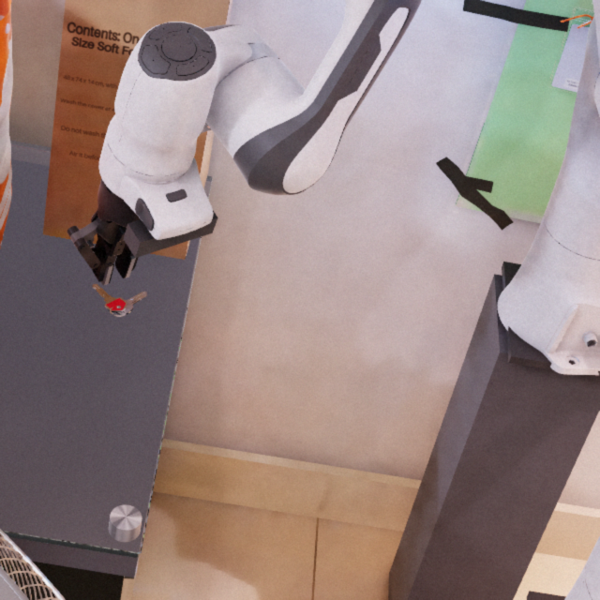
Point x=76, y=100 to point x=72, y=567, how far? Answer in feet.
1.6 feet or so.
Point x=392, y=396 to point x=185, y=573, how far? Answer in feet.
1.3 feet or so.
Point x=306, y=450 to point x=557, y=44, how far? Answer in feet.
2.5 feet or so.
Camera distance of point x=392, y=396? Answer in feet.
Close to 6.7 feet.
Compute the depth of point x=565, y=252 in camera coordinates. Answer in feet.
5.1 feet, roughly.
